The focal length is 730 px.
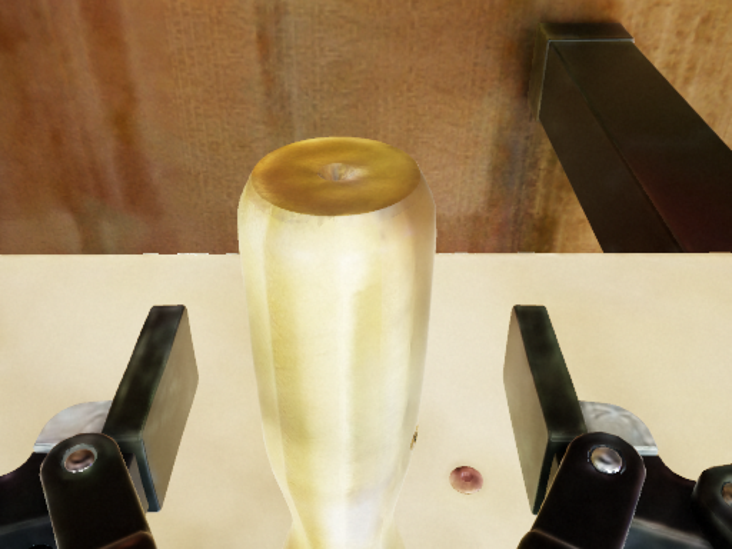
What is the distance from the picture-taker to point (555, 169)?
1036mm

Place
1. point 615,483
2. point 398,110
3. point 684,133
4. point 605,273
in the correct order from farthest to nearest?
point 398,110, point 684,133, point 605,273, point 615,483

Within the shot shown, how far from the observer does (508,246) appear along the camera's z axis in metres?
1.113

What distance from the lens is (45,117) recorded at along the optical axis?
0.985 metres

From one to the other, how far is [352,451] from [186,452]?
0.199m

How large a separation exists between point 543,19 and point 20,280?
28.53 inches

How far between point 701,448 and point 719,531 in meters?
0.240

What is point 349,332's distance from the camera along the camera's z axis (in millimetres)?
122

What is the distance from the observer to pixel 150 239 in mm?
1101

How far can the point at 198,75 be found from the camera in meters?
0.951

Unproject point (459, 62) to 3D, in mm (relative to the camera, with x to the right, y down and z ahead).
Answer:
(122, -276, 944)

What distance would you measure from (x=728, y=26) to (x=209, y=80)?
66.8 centimetres

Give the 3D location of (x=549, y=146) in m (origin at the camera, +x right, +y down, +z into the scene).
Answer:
(0.257, -0.179, 1.015)

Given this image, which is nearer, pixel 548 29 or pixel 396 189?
pixel 396 189

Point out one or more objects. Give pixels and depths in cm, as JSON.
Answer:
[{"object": "foosball rod", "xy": [371, 238], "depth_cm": 11.4}]

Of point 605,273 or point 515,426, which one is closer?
point 515,426

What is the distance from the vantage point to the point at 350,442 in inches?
5.44

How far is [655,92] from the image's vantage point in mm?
738
